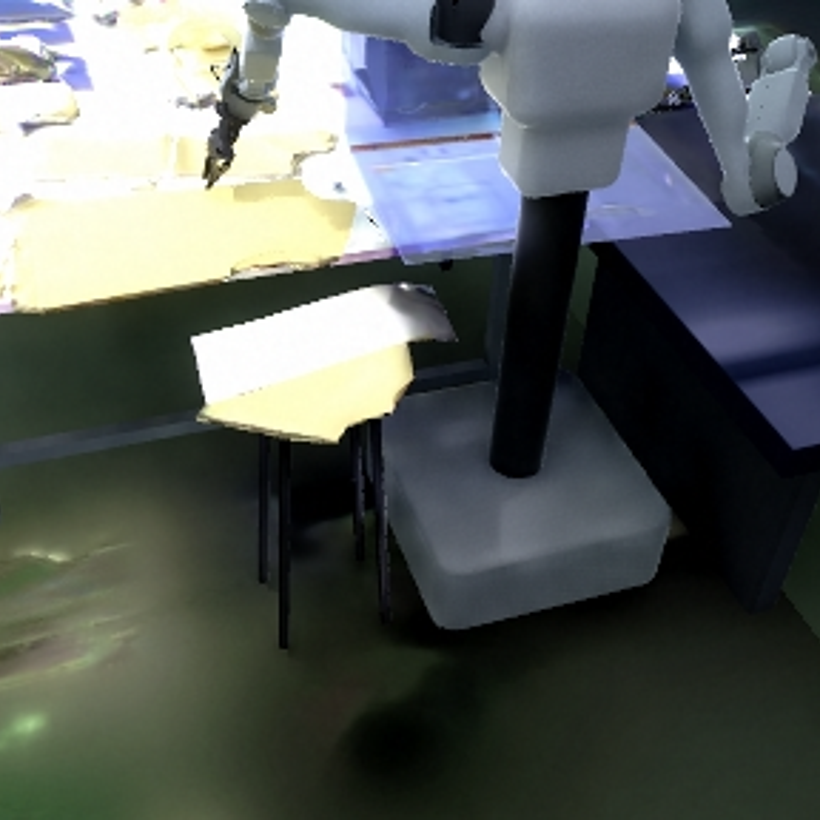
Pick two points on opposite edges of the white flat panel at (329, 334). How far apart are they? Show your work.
Actual size ~ 51.9 cm
Edges: (199, 367), (440, 306)
Apparent size = sqrt((440 - 199)**2 + (367 - 306)**2) = 249 px
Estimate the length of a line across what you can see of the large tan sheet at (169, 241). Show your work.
Actual size ~ 66.3 cm
Edges: (34, 259), (352, 219)
Apparent size = sqrt((352 - 34)**2 + (259 - 219)**2) = 321 px
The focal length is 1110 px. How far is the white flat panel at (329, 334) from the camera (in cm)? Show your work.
Distance from the camera = focal length * actual size / apparent size = 1110 * 51.9 / 249 = 231.4 cm
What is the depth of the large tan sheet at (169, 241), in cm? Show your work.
Distance from the camera = focal length * actual size / apparent size = 1110 * 66.3 / 321 = 229.3 cm
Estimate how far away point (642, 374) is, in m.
2.89
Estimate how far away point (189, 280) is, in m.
2.20
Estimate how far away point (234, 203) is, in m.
2.43
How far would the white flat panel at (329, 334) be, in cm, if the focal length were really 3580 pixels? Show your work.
Distance from the camera = focal length * actual size / apparent size = 3580 * 51.9 / 249 = 746.2 cm
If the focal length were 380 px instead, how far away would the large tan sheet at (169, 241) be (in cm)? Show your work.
Distance from the camera = focal length * actual size / apparent size = 380 * 66.3 / 321 = 78.5 cm
